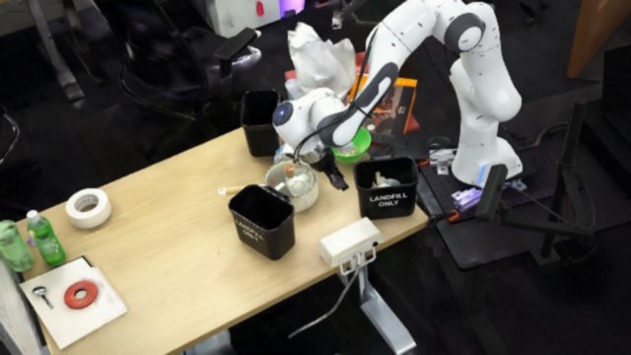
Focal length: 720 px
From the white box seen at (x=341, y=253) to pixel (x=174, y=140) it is 186 cm.
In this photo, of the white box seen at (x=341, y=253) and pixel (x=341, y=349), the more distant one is pixel (x=341, y=349).
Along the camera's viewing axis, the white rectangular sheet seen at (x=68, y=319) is 208 cm out.
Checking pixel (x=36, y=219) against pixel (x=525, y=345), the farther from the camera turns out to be pixel (x=525, y=345).
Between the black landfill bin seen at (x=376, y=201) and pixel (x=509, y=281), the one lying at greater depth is pixel (x=509, y=281).
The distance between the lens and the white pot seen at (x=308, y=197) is 228 cm.
